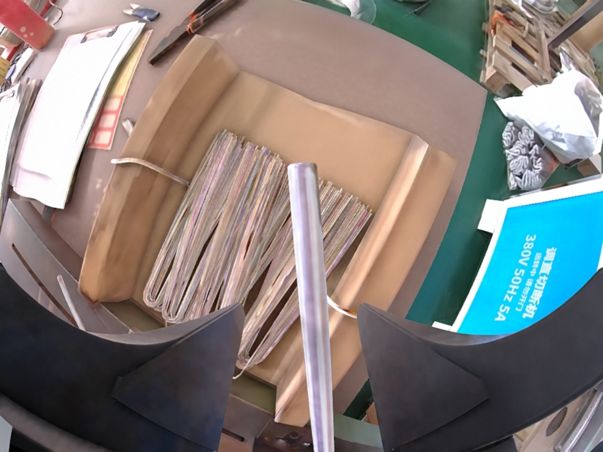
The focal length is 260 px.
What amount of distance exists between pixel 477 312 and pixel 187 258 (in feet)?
2.914

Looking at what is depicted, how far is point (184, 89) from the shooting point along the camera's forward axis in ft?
0.664

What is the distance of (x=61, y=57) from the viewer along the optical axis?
270 millimetres

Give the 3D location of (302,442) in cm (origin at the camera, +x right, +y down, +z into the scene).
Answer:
(0.1, 20.9, 19.4)

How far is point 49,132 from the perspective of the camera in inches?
10.04

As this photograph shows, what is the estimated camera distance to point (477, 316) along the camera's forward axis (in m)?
0.705

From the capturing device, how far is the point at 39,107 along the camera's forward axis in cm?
26.3

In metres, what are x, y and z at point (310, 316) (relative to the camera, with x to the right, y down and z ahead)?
(0.005, 0.050, 0.139)

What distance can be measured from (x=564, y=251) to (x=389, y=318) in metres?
0.762

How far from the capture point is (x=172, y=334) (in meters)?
0.061

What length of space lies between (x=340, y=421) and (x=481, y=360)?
27.0 cm

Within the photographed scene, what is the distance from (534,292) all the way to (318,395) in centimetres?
73.0

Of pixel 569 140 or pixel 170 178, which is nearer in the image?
pixel 170 178

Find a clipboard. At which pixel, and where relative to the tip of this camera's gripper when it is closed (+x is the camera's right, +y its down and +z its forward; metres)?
(39, 168), offset (-0.394, -0.128, 0.126)

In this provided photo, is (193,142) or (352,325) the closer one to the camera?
(352,325)

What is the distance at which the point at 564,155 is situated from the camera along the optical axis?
682 millimetres

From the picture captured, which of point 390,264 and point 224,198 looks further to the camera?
point 224,198

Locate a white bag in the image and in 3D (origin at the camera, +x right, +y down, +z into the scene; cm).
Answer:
[564,128], at (101.7, -37.9, 60.3)

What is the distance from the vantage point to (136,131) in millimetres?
199
